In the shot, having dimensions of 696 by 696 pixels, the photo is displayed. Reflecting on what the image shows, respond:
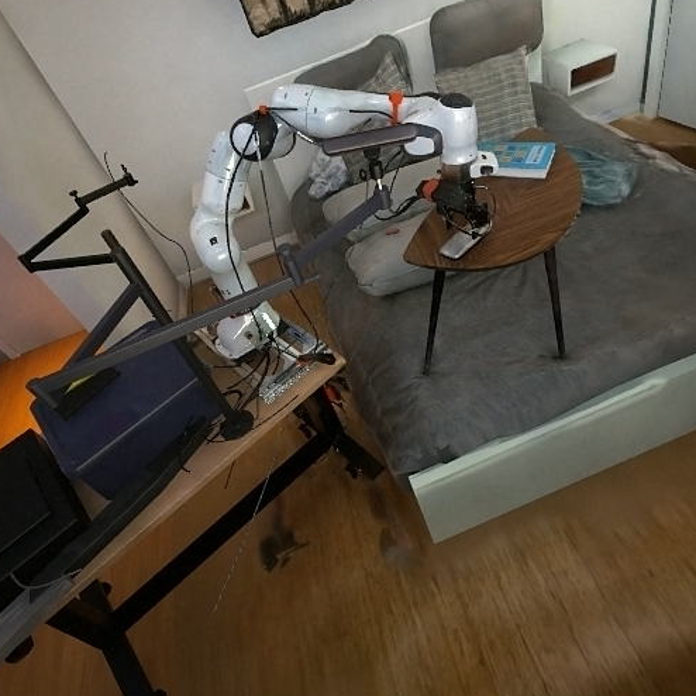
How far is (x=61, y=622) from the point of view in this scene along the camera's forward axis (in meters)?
1.594

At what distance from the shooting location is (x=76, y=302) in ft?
7.048

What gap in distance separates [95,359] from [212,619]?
1.396m

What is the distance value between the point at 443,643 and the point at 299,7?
113.85 inches

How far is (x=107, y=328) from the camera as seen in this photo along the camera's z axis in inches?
40.21

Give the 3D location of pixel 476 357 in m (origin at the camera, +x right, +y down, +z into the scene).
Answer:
(0.435, 0.030, 1.711)

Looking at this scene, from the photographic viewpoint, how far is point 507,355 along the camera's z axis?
5.544 feet

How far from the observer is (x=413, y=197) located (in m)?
1.205

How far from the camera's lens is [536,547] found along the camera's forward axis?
5.693 feet

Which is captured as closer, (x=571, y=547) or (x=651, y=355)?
(x=651, y=355)

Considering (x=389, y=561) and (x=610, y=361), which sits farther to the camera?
(x=389, y=561)

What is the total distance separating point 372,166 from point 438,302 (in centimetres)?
66.4

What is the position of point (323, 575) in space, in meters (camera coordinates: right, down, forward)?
(-0.087, 0.828, 1.884)

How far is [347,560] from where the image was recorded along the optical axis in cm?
189.8

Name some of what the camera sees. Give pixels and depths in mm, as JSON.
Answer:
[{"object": "wooden side table", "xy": [534, 234], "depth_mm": 1329}]

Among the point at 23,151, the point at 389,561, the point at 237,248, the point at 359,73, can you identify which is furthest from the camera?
the point at 359,73

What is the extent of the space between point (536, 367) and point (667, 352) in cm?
40.7

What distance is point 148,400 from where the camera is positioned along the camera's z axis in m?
1.399
